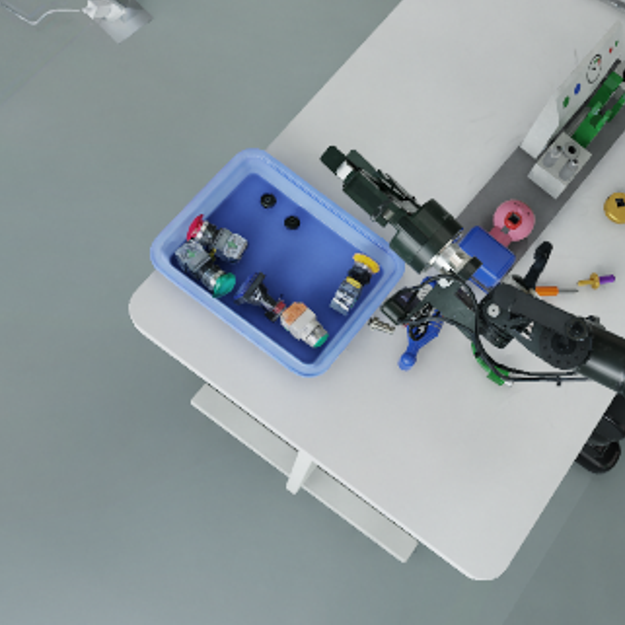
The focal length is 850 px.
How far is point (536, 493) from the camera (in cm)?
112.7
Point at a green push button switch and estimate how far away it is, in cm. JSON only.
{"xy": [203, 267], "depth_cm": 109.6}
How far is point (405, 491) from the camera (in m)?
1.096
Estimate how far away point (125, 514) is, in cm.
172.3
